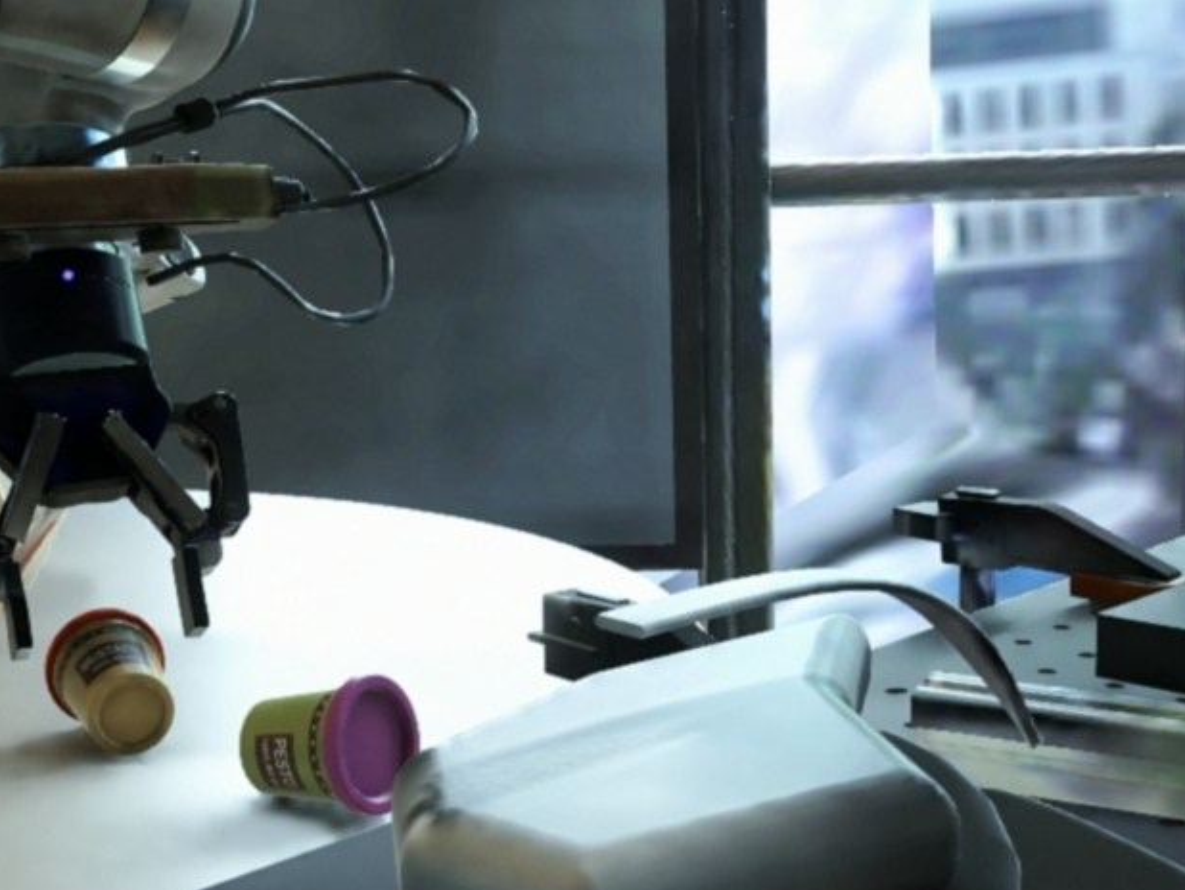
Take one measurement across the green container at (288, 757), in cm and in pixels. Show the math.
Physical size: about 3.8 cm
Opposite edges: (288, 696), (289, 797)
Size in the image = sqrt((289 - 288)^2 + (797 - 696)^2) = 101 px
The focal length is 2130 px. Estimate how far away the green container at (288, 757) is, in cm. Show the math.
Depth = focal length * physical size / size in the image = 2130 * 3.8 / 101 = 80.1 cm
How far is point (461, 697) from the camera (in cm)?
95.2
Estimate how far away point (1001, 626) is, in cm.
81.6
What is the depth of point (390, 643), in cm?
105.0
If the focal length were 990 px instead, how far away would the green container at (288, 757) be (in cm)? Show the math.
Depth = focal length * physical size / size in the image = 990 * 3.8 / 101 = 37.2 cm
